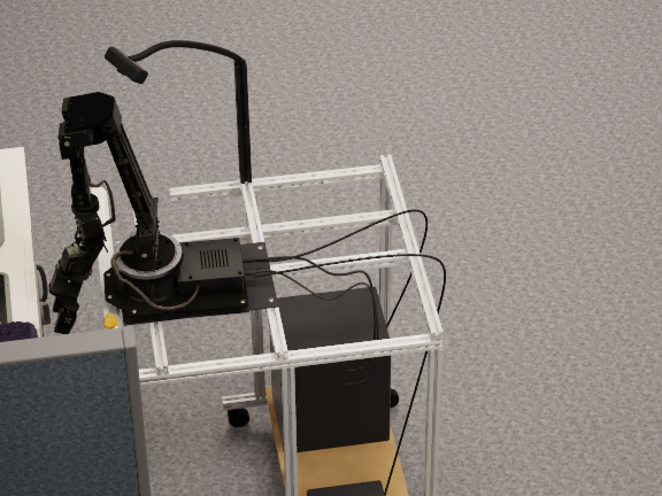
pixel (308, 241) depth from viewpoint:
14.8 feet
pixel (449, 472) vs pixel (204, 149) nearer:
Pixel (449, 472)
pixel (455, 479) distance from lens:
13.1 feet
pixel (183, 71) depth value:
16.3 feet
